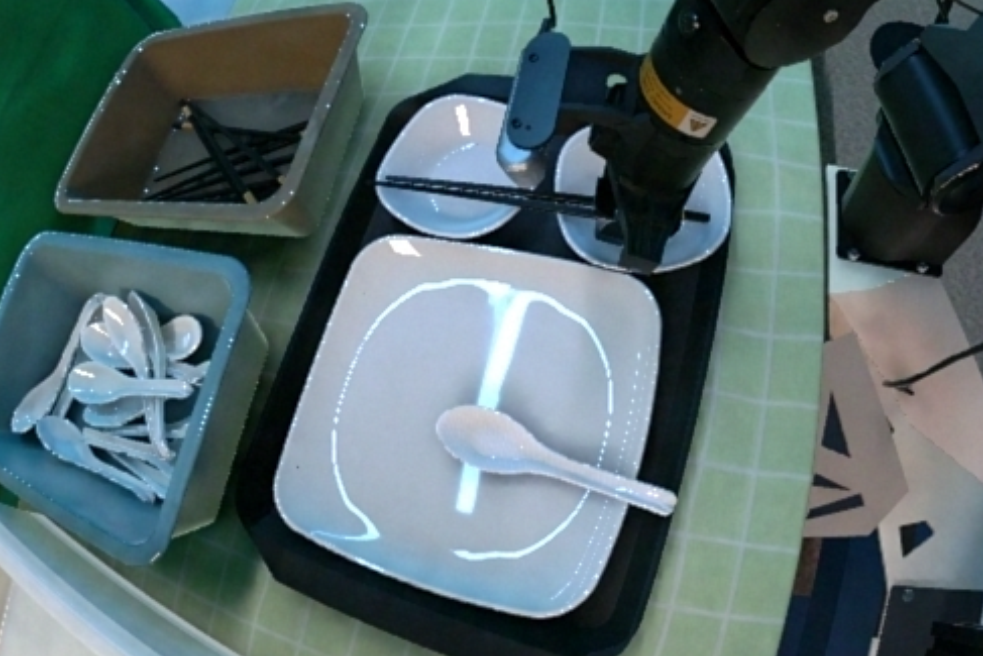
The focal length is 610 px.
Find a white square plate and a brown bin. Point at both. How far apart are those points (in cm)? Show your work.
White square plate: pixel (594, 408), depth ≈ 38.5 cm
Brown bin: pixel (206, 71), depth ≈ 59.9 cm
Gap across the image ≈ 47.7 cm
Depth gap = 59.9 - 38.5 = 21.4 cm
Distance = sqrt(gap across the image^2 + depth gap^2) = sqrt(47.7^2 + 21.4^2) = 52.3 cm
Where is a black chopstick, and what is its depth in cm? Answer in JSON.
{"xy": [537, 206], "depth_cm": 42.2}
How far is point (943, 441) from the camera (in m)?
0.316
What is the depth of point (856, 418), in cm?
34.1
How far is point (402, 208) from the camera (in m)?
0.465
